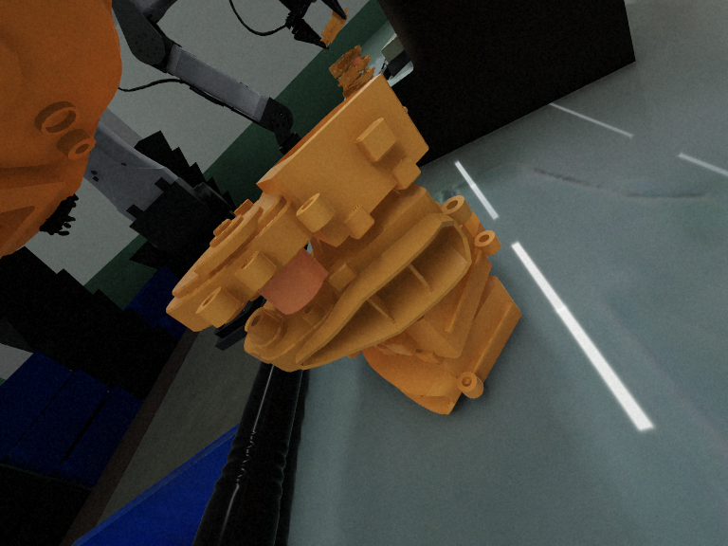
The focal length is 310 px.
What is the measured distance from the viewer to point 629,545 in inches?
3.30

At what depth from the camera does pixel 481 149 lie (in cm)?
27.3

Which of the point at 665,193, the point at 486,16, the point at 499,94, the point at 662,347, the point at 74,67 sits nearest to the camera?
the point at 74,67

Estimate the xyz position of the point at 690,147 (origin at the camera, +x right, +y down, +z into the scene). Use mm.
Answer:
(152, -58, 146)

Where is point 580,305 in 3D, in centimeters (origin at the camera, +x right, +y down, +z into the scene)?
(9.1, 1.4, 13.2)

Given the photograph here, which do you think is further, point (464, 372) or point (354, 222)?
point (464, 372)

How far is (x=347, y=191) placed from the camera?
0.304 ft

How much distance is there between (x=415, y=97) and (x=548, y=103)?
10.7cm

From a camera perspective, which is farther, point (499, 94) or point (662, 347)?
point (499, 94)

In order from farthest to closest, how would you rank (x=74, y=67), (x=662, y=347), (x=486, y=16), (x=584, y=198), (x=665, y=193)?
(x=486, y=16)
(x=584, y=198)
(x=665, y=193)
(x=662, y=347)
(x=74, y=67)

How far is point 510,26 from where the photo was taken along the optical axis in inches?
8.66

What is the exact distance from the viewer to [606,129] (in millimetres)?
190

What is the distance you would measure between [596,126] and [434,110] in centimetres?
13.0

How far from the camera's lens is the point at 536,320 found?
0.14 metres

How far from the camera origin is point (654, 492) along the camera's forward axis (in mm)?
87

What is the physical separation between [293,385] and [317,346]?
11.8cm

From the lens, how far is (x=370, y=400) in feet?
0.57

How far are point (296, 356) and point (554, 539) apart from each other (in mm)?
96

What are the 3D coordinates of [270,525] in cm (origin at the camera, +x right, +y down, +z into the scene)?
(-4.3, 11.7, 14.6)

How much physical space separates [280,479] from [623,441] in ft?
0.50

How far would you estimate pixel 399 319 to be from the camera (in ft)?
0.34

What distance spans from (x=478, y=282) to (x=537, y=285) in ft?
0.15

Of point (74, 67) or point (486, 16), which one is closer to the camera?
point (74, 67)
